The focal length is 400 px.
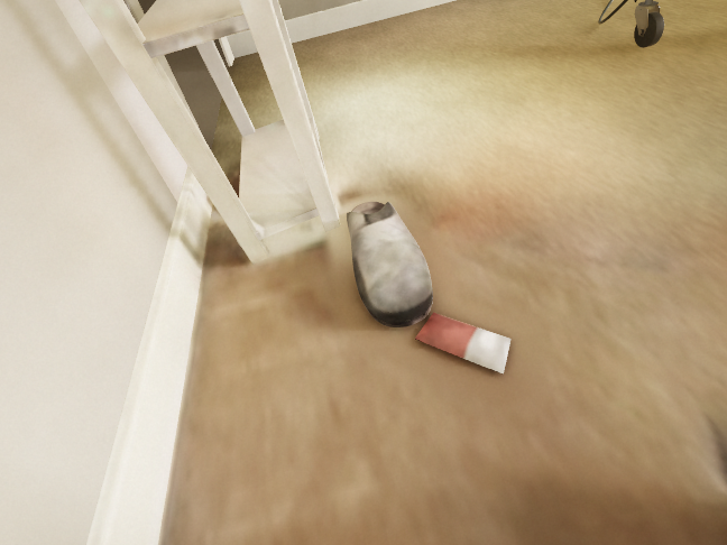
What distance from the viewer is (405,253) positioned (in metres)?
0.573

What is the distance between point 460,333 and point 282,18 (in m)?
0.696

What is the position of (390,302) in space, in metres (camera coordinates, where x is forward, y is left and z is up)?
(0.541, -0.039, -0.041)

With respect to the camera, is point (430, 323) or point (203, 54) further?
point (203, 54)

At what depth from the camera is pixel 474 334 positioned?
51.2 cm

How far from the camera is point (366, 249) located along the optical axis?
23.07 inches

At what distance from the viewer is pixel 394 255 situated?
0.571m

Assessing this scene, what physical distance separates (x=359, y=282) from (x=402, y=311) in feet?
0.263

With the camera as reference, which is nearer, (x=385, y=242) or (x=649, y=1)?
(x=385, y=242)

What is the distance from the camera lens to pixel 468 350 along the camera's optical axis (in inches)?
19.63

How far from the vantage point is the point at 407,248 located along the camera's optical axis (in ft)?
1.902

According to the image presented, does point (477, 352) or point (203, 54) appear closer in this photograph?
point (477, 352)

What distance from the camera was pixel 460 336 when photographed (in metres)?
0.511

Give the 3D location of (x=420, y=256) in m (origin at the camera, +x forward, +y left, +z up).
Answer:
(0.580, -0.084, 0.023)

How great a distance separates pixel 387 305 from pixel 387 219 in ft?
0.476

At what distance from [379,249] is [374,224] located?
0.048 m

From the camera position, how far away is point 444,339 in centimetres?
51.5
